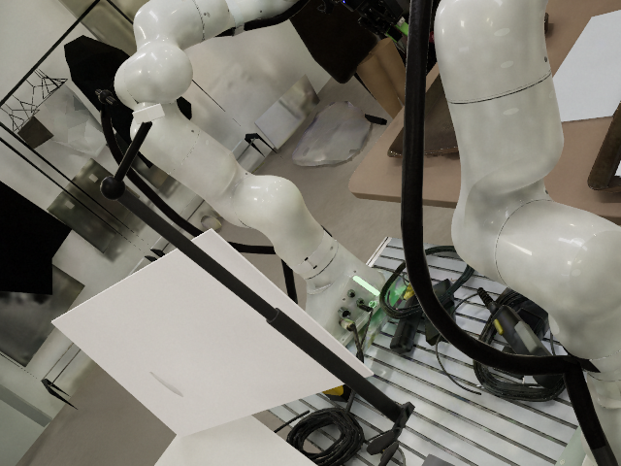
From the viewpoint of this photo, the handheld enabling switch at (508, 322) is 1.27 m away.
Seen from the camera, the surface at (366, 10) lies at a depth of 1.70 m.
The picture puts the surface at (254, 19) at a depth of 1.68 m.
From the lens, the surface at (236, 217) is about 1.58 m away.
